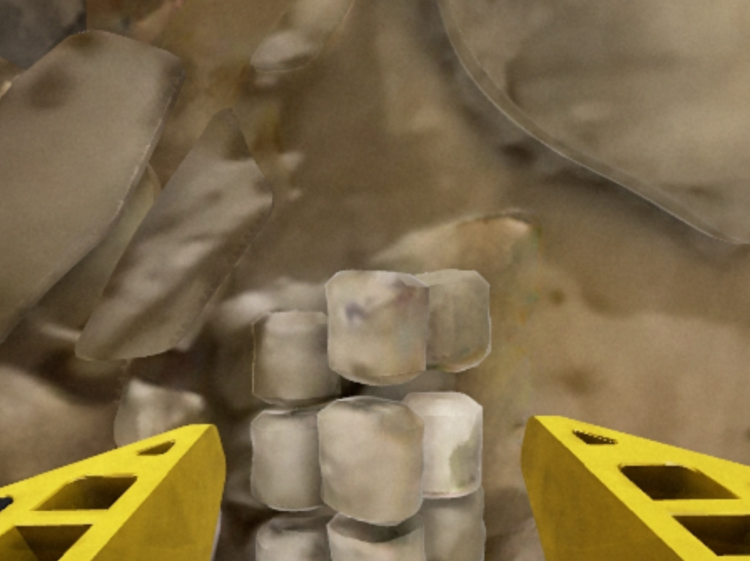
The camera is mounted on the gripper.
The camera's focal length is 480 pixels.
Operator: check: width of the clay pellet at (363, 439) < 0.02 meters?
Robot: no
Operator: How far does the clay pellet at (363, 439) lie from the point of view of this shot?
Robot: 0.186 meters
